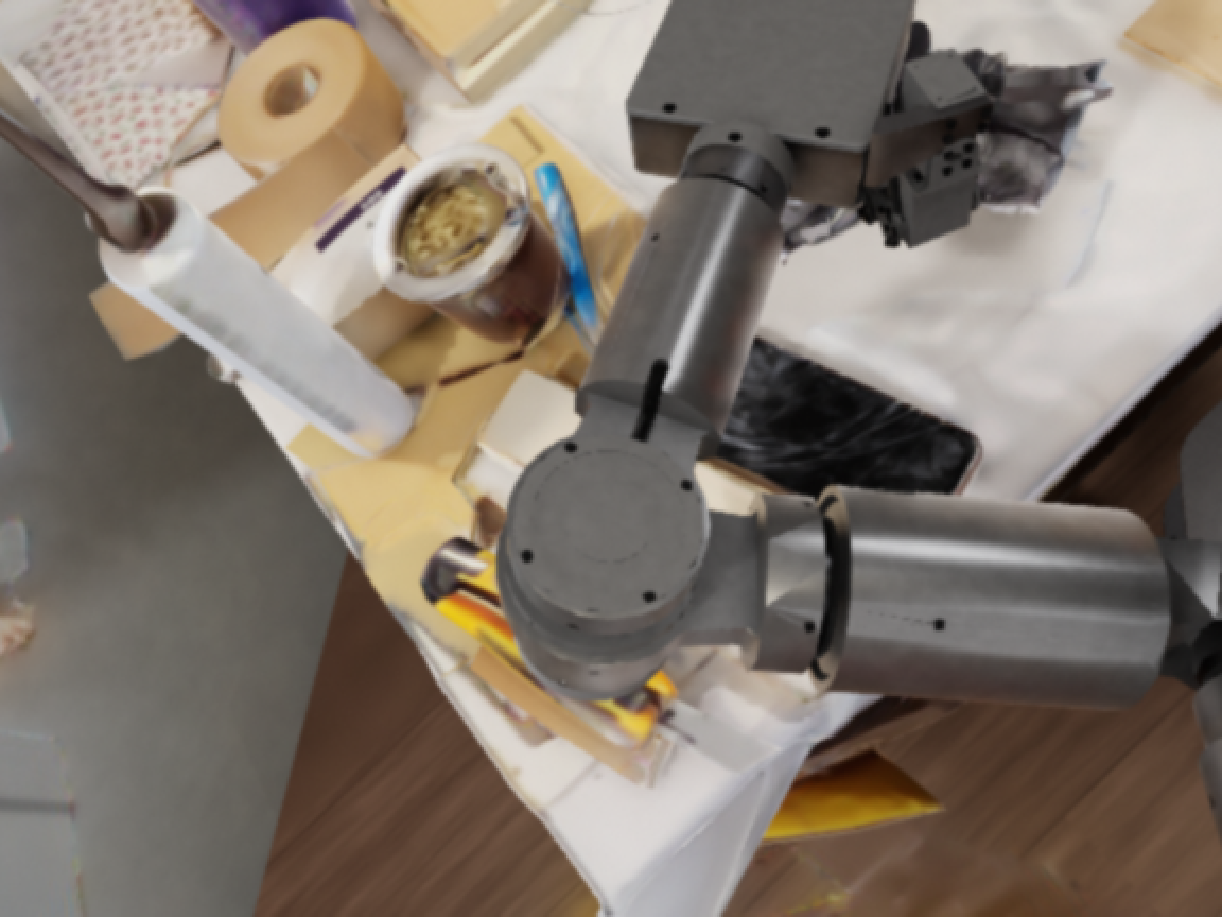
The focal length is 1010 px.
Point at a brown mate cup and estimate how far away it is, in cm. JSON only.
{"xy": [476, 221], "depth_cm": 56.8}
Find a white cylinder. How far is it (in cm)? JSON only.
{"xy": [175, 277], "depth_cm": 46.1}
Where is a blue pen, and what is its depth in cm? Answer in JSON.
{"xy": [544, 175], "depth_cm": 66.1}
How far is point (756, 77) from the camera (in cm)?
38.6
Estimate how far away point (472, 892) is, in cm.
153.2
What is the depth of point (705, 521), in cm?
31.2
